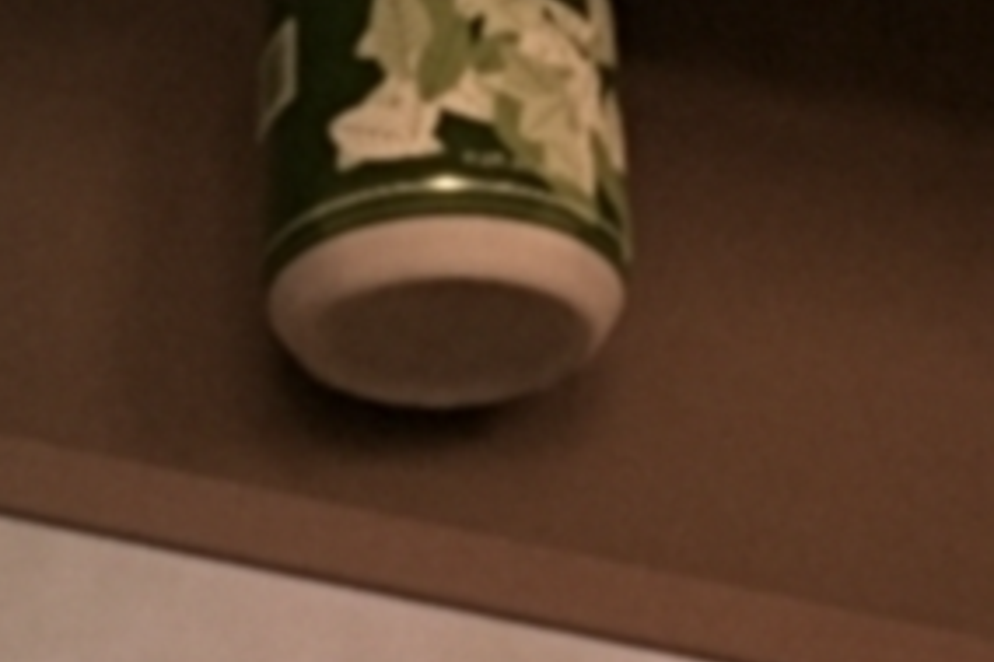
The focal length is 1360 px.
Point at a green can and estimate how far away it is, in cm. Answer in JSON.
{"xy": [383, 215], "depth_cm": 21.0}
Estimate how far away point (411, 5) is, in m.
0.221
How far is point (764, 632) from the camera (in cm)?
15.4
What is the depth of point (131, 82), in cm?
28.8
